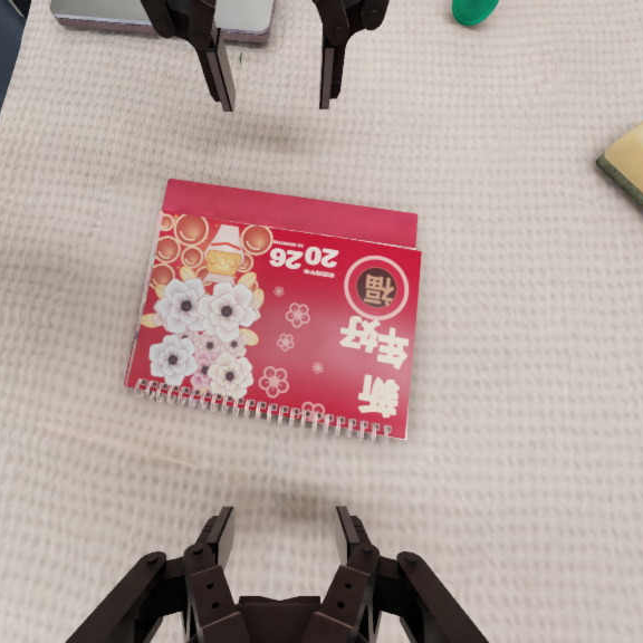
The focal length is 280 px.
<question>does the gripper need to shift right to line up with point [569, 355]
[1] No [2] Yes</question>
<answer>[2] Yes</answer>
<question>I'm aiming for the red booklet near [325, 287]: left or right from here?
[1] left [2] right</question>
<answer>[2] right</answer>
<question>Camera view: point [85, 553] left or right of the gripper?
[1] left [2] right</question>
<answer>[1] left</answer>
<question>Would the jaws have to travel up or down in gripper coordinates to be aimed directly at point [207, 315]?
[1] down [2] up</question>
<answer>[2] up</answer>
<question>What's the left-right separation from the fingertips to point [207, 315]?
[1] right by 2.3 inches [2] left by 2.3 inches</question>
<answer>[2] left by 2.3 inches</answer>
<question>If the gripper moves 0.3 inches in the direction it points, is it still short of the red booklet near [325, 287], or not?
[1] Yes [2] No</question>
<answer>[1] Yes</answer>
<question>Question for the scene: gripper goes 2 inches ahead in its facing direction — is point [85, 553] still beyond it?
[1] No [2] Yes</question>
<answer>[1] No</answer>
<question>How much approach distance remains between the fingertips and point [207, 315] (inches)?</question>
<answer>0.9 inches</answer>
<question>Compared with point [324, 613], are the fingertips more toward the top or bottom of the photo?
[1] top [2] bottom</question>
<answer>[1] top</answer>
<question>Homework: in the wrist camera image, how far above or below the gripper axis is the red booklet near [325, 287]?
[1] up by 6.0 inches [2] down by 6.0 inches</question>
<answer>[1] up by 6.0 inches</answer>
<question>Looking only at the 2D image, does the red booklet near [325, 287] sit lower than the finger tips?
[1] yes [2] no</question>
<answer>[2] no</answer>
